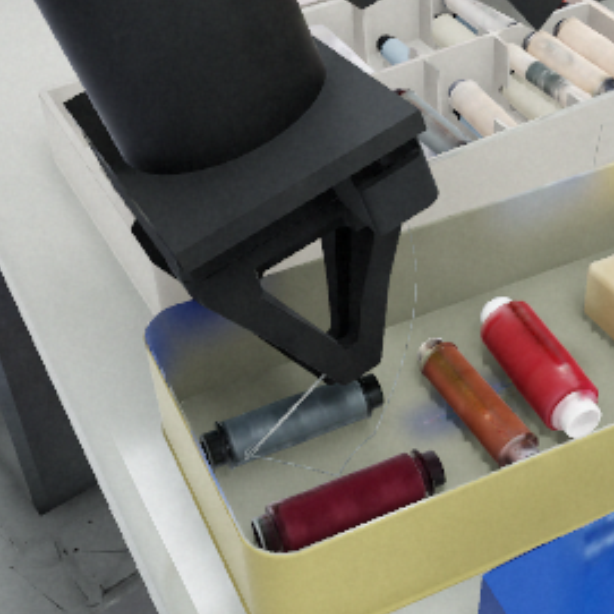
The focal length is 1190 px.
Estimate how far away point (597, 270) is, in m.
0.423
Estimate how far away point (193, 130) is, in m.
0.280
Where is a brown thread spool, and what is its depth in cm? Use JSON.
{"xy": [513, 447], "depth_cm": 37.8}
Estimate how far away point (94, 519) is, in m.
1.076
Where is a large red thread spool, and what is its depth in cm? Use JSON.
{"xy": [540, 361], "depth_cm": 39.6}
